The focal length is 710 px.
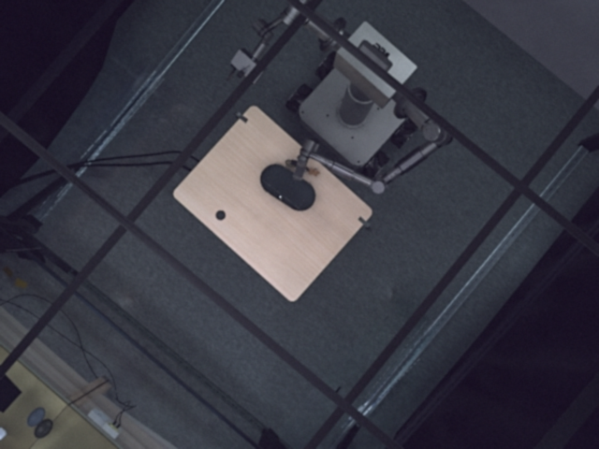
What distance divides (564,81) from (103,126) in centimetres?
280.6

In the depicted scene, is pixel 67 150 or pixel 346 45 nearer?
pixel 346 45

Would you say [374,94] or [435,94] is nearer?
[374,94]

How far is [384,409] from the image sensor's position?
165.25 inches

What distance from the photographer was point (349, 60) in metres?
2.98

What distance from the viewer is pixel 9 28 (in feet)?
9.92

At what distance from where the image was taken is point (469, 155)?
4306 millimetres

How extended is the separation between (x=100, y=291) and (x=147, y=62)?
4.593 ft

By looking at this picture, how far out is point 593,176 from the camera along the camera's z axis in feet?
14.14

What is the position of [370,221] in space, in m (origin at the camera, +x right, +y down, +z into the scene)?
(0.422, -0.020, 4.269)

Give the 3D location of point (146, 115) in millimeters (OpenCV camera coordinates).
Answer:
(-919, -655, 4288)

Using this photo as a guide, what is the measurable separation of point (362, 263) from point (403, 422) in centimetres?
96.3

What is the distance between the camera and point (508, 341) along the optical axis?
12.141 ft

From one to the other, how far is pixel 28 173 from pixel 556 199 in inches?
124.55

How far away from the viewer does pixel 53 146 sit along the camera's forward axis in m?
4.27

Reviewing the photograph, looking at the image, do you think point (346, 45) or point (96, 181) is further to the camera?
point (96, 181)

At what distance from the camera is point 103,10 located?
3.15m

